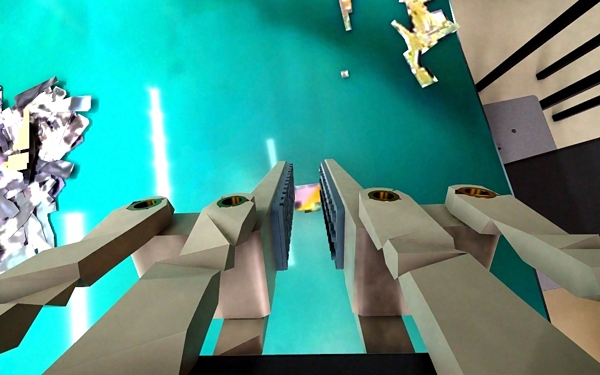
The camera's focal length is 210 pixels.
How far must you still advance to be level with the pale yellow scrap at (23, 134)? Answer in mm. Answer: roughly 43 mm
The pale yellow scrap at (23, 134) on the left side of the tool? Answer: yep
